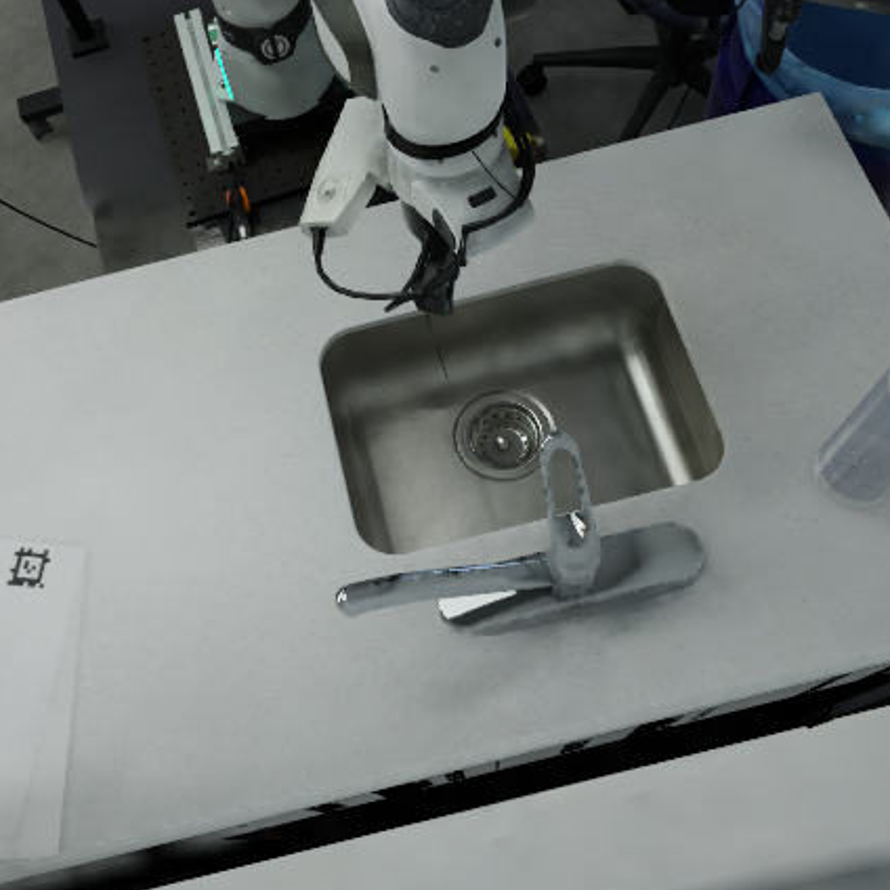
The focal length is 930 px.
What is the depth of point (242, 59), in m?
1.17
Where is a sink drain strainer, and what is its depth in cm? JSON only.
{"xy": [502, 441], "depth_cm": 112.1}
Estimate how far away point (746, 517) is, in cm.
88.8
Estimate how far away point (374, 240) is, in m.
1.06
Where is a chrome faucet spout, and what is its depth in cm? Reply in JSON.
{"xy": [374, 590], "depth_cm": 75.6}
